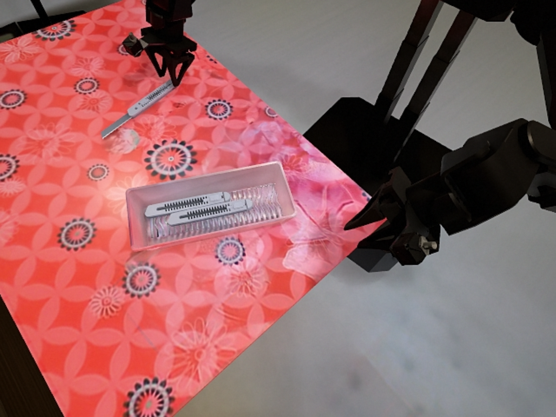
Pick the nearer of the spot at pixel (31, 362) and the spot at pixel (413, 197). That would be the spot at pixel (413, 197).
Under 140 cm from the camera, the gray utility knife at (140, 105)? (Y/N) Y
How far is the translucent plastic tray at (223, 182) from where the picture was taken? I'd estimate 64.1 cm.
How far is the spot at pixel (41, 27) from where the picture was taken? About 199.8 cm from the camera.
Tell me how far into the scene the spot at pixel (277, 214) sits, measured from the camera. Roughly 64.3 cm.
